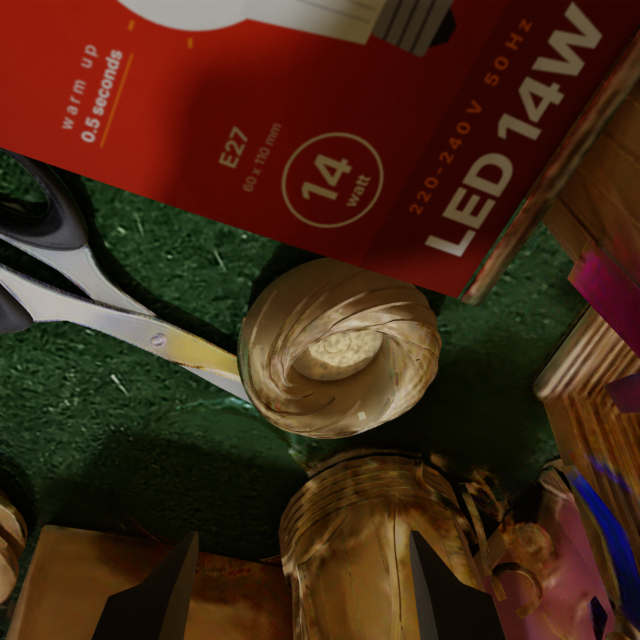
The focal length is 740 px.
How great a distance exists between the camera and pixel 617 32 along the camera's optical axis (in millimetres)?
137

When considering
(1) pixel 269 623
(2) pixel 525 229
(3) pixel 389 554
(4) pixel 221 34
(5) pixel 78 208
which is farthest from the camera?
(1) pixel 269 623

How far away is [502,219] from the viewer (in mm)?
157

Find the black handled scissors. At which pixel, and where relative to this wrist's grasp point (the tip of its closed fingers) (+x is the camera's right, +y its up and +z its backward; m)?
[56,239], offset (-0.072, 0.077, -0.029)

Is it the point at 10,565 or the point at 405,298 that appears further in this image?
the point at 10,565

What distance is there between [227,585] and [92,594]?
5.6 cm

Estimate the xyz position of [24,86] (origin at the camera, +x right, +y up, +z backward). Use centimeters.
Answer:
(-5.0, 4.0, -12.5)

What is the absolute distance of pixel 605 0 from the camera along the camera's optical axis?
5.26 inches

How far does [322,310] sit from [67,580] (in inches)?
5.85

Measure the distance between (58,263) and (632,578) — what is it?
0.635ft

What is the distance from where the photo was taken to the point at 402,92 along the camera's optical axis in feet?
0.45

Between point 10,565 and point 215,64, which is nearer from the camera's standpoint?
point 215,64

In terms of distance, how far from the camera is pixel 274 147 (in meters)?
0.14

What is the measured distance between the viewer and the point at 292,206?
0.481 feet

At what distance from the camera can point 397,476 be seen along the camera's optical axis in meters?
0.28

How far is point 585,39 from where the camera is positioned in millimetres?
137

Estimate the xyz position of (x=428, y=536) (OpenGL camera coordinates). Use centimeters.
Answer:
(3.9, -7.7, -26.3)

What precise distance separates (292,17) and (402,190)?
0.132 feet
